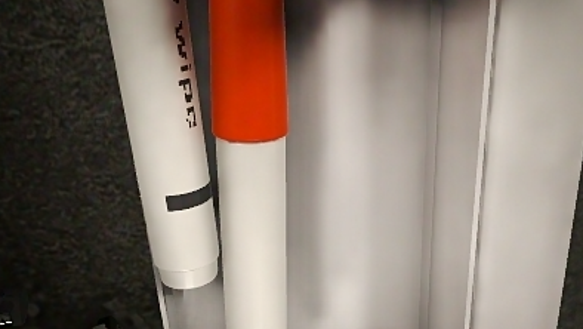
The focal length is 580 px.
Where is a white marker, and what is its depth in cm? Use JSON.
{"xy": [258, 251], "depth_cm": 12.7}
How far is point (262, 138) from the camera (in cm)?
11.7
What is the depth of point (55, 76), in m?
0.719
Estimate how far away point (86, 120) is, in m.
0.748
